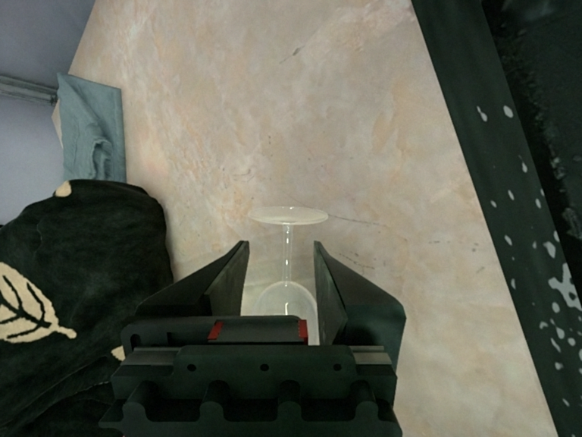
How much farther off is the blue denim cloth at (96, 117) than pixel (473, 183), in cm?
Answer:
22.7 centimetres.
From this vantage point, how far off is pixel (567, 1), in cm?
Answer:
11.3 centimetres.
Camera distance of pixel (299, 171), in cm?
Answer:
20.3 centimetres.
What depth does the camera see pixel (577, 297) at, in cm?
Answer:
12.7 centimetres.
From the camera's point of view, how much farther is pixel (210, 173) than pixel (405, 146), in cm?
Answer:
10.9 centimetres.
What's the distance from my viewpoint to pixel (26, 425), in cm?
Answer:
23.6 centimetres.
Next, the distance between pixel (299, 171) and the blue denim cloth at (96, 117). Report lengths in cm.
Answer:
41.4 centimetres.
